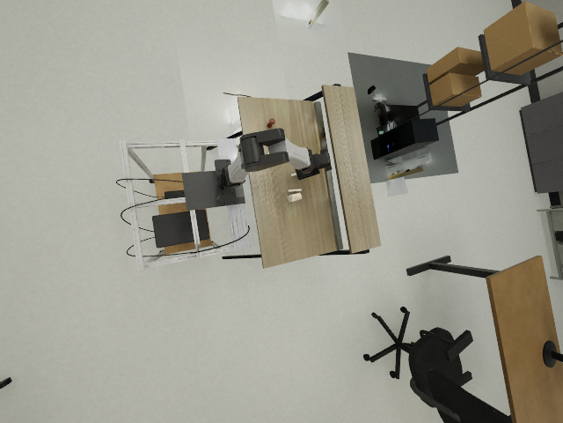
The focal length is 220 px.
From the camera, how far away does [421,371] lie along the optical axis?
1.587m

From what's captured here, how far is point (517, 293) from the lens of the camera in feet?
5.441

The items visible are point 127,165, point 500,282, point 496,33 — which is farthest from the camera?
point 500,282

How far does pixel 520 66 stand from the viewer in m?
1.448

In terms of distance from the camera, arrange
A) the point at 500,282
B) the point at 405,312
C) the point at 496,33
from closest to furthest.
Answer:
the point at 496,33, the point at 500,282, the point at 405,312

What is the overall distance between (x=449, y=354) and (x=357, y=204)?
124.3 centimetres

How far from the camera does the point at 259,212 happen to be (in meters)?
1.007

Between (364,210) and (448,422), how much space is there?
5.218 ft

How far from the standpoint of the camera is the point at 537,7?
51.89 inches

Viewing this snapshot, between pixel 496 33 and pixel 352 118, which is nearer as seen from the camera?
pixel 352 118

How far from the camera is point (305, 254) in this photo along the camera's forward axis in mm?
1072

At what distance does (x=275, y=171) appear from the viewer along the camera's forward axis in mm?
1052

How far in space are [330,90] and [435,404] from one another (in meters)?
2.009

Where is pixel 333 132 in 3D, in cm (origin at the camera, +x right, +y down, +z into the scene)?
(24.6, -37.0, 102.8)

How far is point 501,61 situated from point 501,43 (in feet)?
0.343

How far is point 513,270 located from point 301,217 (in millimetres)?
1812

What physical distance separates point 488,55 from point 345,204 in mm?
1522

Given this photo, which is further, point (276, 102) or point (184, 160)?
point (276, 102)

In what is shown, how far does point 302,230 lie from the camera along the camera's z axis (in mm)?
1076

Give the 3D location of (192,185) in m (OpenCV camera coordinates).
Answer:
(-0.371, -0.108, 0.909)

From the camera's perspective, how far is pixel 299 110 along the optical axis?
3.693 ft

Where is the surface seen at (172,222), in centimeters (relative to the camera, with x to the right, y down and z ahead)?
(-54.6, 5.5, 109.9)

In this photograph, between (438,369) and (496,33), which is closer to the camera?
(496,33)
